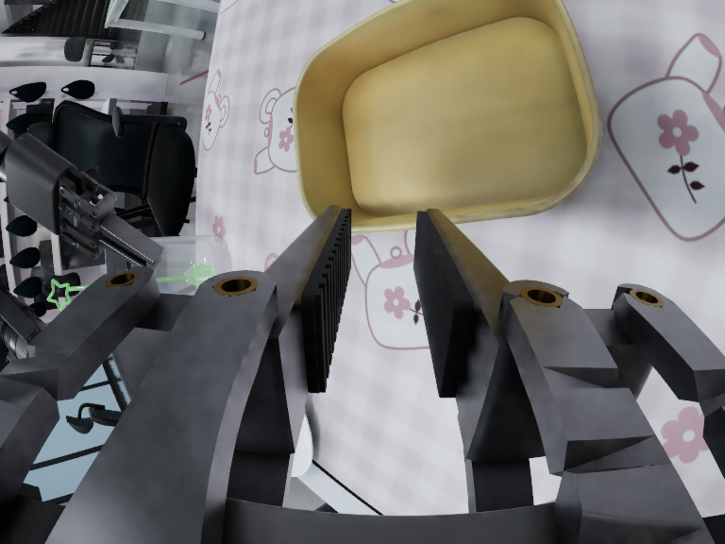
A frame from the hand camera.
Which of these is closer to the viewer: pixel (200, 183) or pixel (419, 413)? pixel (419, 413)
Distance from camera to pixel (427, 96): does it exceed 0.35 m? nope
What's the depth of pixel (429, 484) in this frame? 0.234 m
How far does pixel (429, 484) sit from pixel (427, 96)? 0.267 m
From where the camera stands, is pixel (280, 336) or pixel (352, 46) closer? pixel (280, 336)
